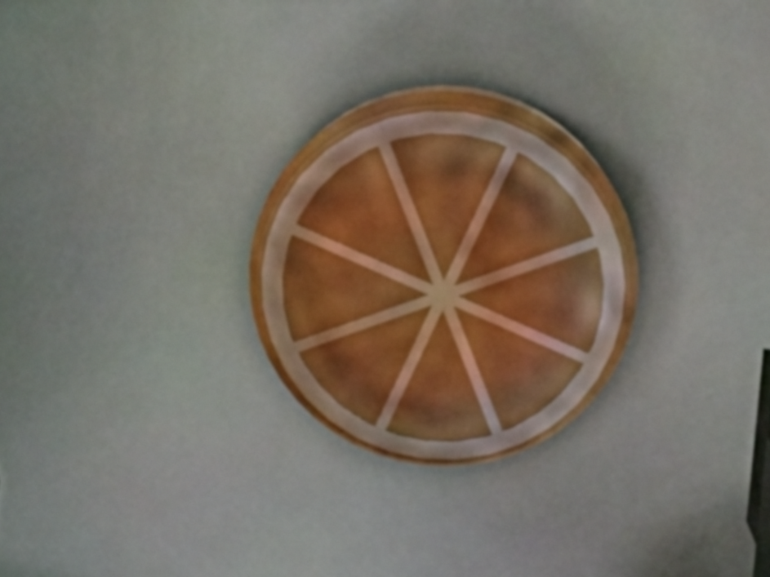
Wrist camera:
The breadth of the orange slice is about 2.2 inches.
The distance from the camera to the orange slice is 5.5 inches.
